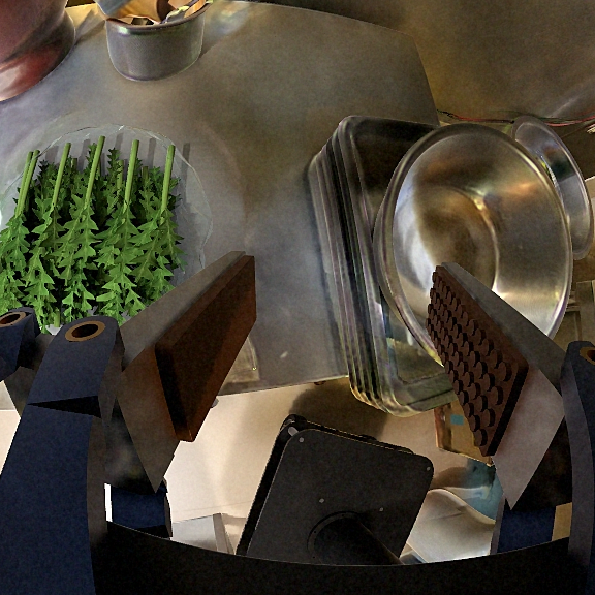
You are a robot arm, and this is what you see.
Operator check: the green leafy stalk at x=70, y=246 left or right of TCP?

Left

Operator check: the metal container at x=148, y=49 left or right of TCP?

Left

Operator check: the spot at pixel x=493, y=262 left or right of TCP?

Right

Operator check: the spot at pixel x=49, y=251 left or right of TCP?

Left

How far apart are the fingertips and the spot at pixel x=350, y=332? Use meters.

0.259 metres

how far ahead along the gripper direction is the metal container at x=148, y=49
Use meters.

0.274 metres

how far do the fingers have to go forward to get to the green leafy stalk at x=70, y=246
Use meters.

0.171 metres

Does the TCP fall short of the spot at pixel x=493, y=262 after 0.2 metres along its heading?

Yes

